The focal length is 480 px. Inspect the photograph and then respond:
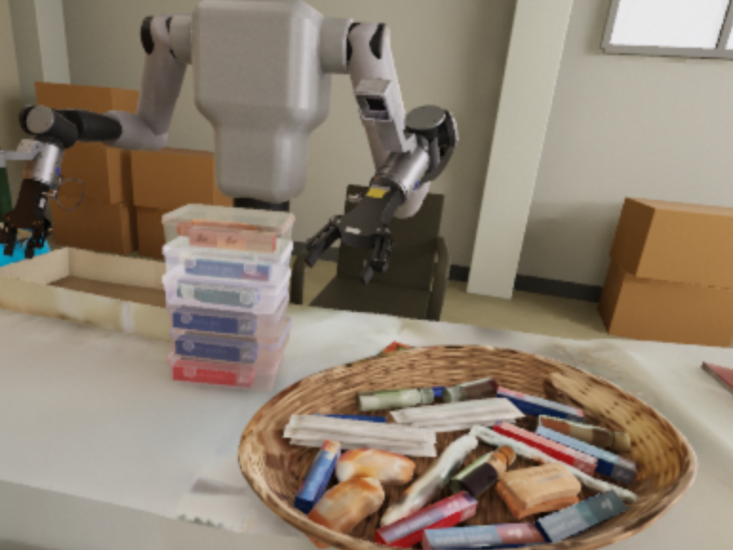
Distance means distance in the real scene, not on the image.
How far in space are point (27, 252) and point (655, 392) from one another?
1.143 m

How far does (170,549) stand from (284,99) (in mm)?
771

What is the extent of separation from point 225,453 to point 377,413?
0.200m

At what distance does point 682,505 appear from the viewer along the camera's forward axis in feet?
1.803

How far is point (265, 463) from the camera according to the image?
498mm

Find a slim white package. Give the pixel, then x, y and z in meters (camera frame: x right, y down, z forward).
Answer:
(398, 417), at (0.037, 0.175, 0.585)

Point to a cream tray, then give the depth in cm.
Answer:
(130, 290), 100.9 cm

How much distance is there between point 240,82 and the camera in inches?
37.25

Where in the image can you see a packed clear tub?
(238, 290)

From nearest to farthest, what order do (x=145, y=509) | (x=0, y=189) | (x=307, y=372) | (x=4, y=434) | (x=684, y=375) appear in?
1. (x=145, y=509)
2. (x=4, y=434)
3. (x=307, y=372)
4. (x=684, y=375)
5. (x=0, y=189)

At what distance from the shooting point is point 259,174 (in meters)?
1.009

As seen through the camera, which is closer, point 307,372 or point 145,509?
point 145,509

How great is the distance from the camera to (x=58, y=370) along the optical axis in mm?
691

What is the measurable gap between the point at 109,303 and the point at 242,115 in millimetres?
445

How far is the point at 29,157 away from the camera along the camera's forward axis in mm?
896

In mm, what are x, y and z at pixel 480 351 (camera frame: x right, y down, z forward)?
(171, 117, 741)

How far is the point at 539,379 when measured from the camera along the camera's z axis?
725 mm

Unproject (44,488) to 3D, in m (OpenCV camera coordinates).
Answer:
(-0.337, 0.222, 0.481)

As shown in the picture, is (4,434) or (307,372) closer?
(4,434)

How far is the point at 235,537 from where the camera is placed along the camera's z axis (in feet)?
1.504
